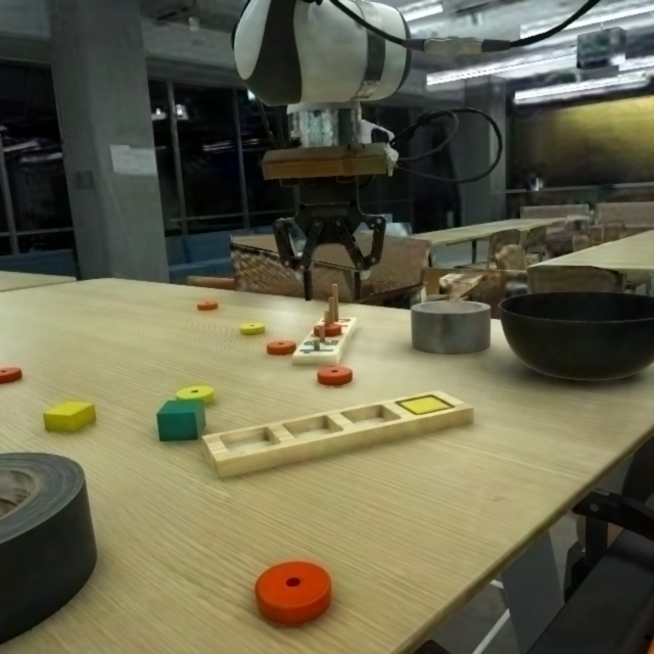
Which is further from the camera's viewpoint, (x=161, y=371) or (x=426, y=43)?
(x=161, y=371)

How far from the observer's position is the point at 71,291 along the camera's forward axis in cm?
148.4

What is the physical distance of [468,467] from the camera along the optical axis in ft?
1.439

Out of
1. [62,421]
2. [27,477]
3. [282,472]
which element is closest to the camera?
[27,477]

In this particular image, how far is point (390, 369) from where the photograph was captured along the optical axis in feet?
2.258

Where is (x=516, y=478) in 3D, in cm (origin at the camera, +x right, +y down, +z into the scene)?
(12.6, 10.1, 41.8)

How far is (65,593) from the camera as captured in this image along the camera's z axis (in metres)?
0.311

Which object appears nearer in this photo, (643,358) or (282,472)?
(282,472)

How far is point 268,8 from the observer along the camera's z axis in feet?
1.841

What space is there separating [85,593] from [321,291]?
33.78 inches

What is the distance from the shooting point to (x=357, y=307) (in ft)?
3.510

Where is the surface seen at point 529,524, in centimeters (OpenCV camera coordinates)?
(11.7, 11.4, 36.1)

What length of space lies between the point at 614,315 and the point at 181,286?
39.64 inches

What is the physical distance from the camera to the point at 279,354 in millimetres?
772

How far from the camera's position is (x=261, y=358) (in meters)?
0.767

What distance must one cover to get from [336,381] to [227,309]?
52.7 cm

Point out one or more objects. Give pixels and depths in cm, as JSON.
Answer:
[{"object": "grey tape roll", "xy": [432, 320], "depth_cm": 73.1}, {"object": "wooden number board", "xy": [305, 354], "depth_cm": 72.3}, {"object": "green cube", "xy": [184, 420], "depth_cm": 51.1}, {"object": "black bowl", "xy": [622, 326], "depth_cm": 55.9}, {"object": "orange disc", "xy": [305, 600], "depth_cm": 28.8}, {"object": "yellow block", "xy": [75, 421], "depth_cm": 54.9}]

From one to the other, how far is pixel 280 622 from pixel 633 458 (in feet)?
2.500
